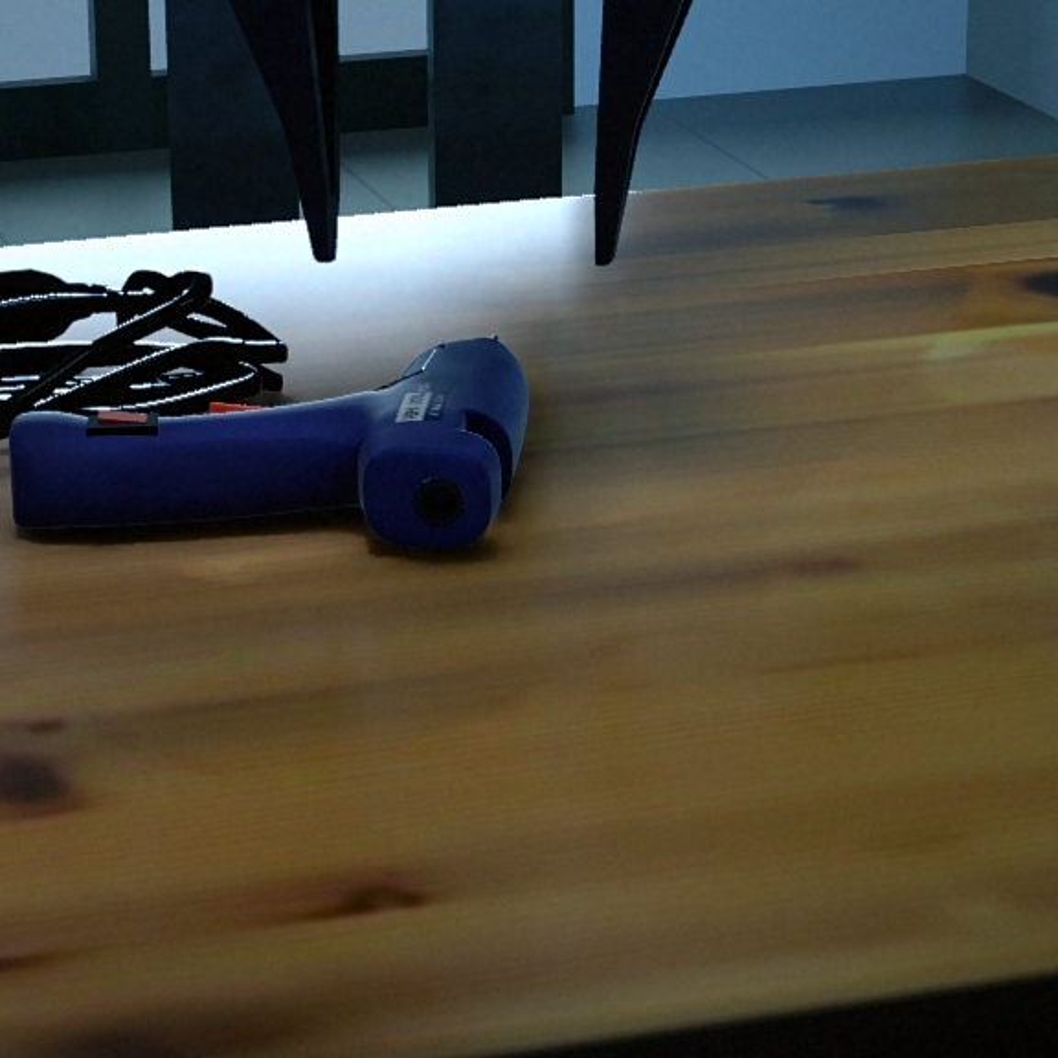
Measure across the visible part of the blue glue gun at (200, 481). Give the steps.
Real span ≈ 11.0 cm
Edges: (12, 510), (523, 434)
Span in pixels = √((523 - 12)² + (510 - 434)²) = 517 px
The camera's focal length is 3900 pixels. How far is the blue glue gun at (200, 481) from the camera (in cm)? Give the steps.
Distance = focal length × real span / span in pixels = 3900 × 11.0 / 517 = 83.0 cm
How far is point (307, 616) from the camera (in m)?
0.785
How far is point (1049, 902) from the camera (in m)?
0.650
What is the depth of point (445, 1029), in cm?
60.9
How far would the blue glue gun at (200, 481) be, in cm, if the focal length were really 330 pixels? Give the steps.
Distance = focal length × real span / span in pixels = 330 × 11.0 / 517 = 7.0 cm
